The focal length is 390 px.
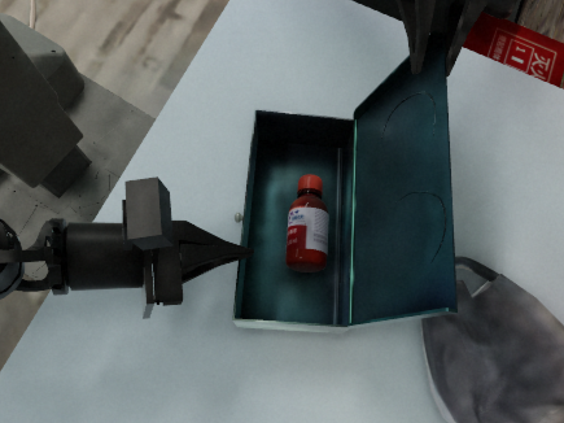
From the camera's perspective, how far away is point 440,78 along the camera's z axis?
1.126 ft

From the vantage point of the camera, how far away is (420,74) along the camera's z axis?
1.220ft

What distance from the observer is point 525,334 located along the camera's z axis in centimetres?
36.9

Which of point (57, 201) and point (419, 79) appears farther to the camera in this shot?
point (57, 201)

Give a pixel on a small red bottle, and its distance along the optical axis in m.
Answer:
(310, 227), 0.433 m

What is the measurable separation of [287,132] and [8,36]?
535 millimetres

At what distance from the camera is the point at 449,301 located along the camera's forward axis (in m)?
0.267

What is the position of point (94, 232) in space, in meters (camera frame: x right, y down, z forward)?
(-0.146, 0.021, 0.331)

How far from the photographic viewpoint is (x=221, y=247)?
36.6 centimetres

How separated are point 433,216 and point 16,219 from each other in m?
1.030

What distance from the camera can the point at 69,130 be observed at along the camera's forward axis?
0.945 metres

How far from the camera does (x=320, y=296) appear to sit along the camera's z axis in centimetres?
44.9

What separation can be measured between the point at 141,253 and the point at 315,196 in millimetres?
208

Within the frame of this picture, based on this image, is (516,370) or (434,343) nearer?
(516,370)

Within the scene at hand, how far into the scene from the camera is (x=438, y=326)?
395 millimetres

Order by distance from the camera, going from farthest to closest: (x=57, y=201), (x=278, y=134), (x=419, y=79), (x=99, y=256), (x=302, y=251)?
(x=57, y=201) > (x=278, y=134) > (x=302, y=251) > (x=419, y=79) > (x=99, y=256)

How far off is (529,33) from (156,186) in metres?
0.977

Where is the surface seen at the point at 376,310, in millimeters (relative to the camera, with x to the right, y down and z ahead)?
(90, 93, 345)
